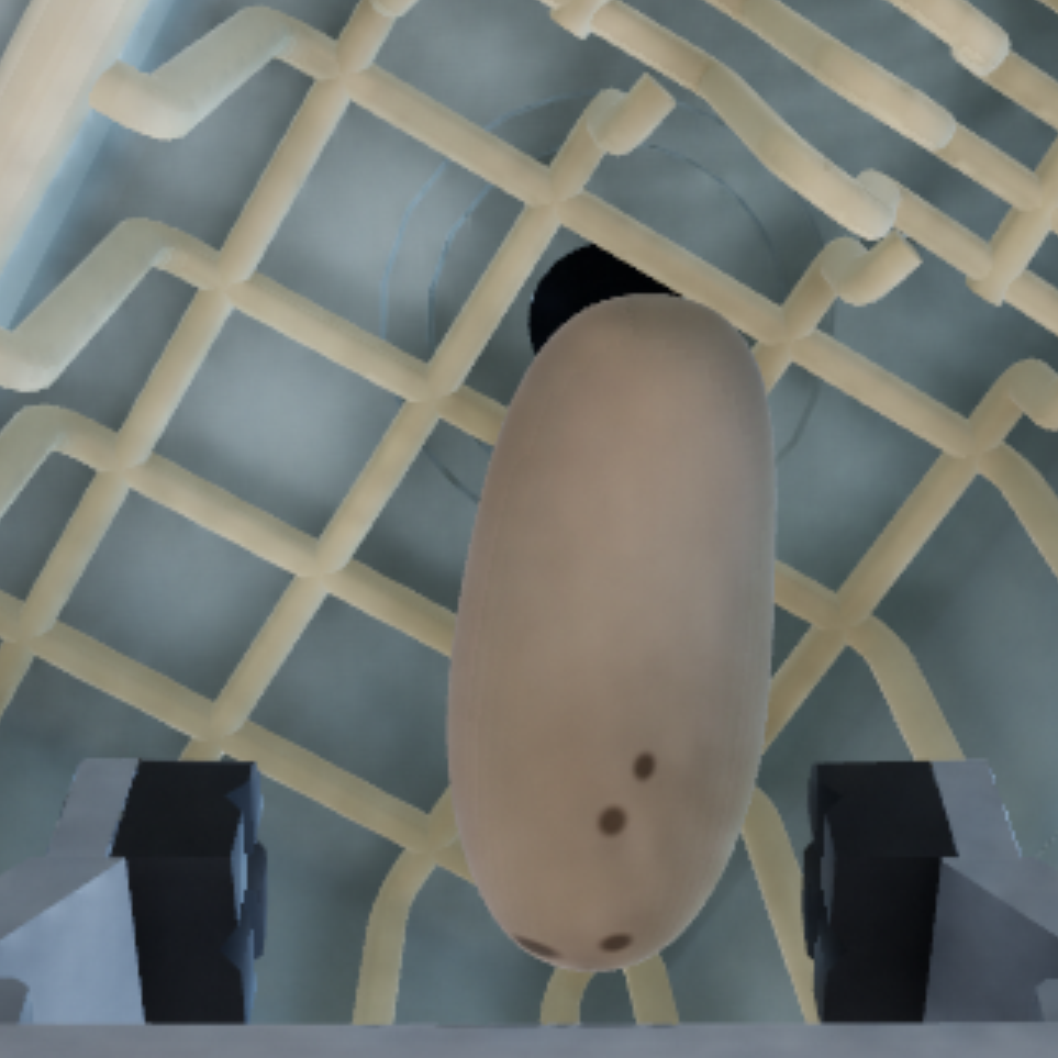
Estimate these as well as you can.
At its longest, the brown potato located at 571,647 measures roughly 2.9 in.
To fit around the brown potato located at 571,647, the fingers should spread 1.3 in.
